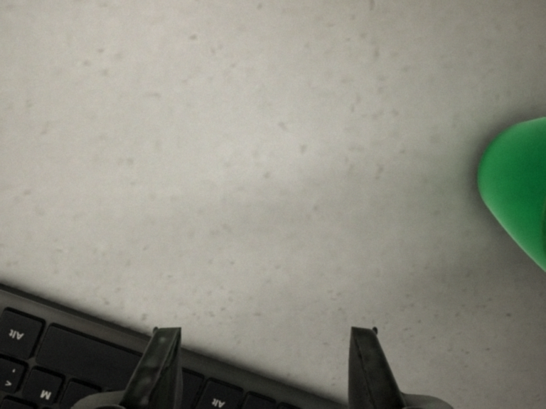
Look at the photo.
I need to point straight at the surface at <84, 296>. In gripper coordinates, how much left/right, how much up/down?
Left: 9.2 cm, down: 2.9 cm
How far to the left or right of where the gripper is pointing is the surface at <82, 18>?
Left: 8.2 cm
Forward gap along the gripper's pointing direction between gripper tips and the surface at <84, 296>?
Approx. 10.6 cm
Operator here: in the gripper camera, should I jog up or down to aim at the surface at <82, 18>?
Up
